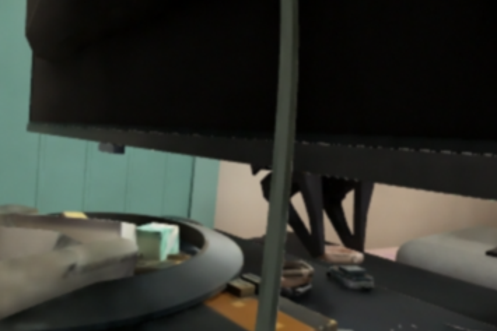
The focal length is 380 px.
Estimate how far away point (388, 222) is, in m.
1.51
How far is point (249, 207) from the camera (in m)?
1.16
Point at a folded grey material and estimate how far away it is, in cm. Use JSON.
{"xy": [13, 277], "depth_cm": 14.0}
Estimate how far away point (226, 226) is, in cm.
112.3
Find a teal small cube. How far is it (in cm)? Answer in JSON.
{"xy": [154, 236], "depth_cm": 23.9}
